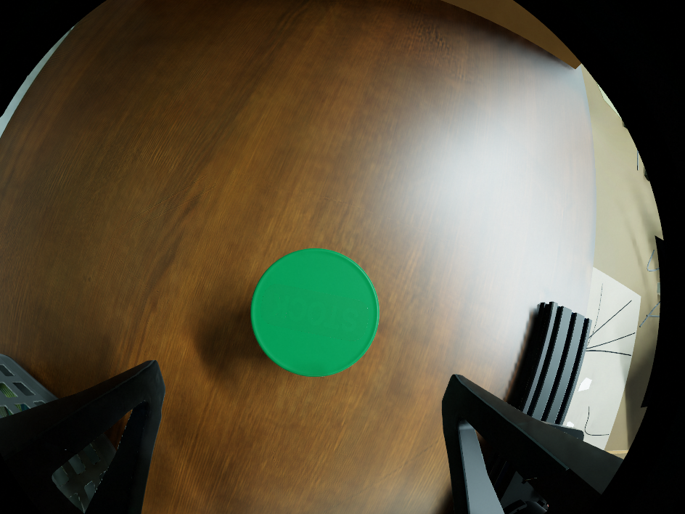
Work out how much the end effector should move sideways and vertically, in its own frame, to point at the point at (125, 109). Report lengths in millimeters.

left by 209; up by 137

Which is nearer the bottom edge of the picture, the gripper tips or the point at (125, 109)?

the gripper tips

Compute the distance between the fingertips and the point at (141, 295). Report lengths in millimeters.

205

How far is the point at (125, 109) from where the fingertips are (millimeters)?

344

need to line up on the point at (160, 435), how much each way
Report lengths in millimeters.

left by 134; down by 143

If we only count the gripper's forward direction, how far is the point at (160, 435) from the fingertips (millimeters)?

74

